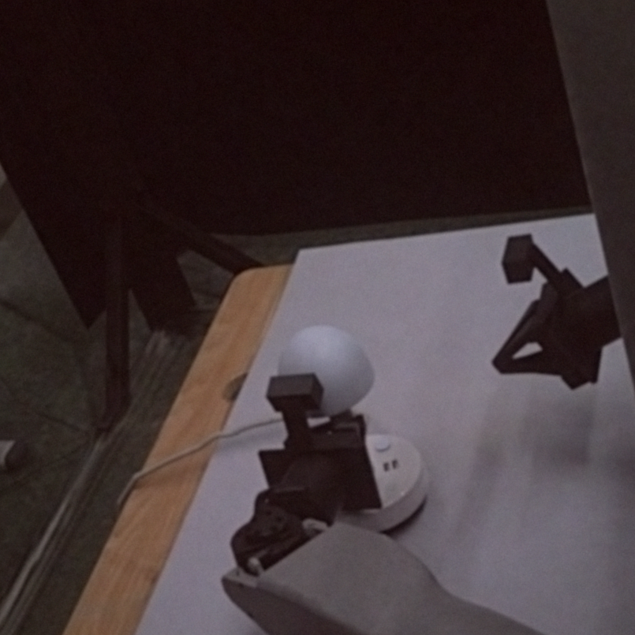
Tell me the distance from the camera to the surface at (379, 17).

2.38 m

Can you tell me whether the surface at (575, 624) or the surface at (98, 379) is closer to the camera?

The surface at (575, 624)

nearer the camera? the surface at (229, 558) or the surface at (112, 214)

The surface at (229, 558)

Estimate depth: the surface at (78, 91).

2.46 m

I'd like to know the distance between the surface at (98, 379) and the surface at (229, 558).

1.50 m

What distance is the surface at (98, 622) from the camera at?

1.32 m

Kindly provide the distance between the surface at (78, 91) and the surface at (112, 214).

0.26 m

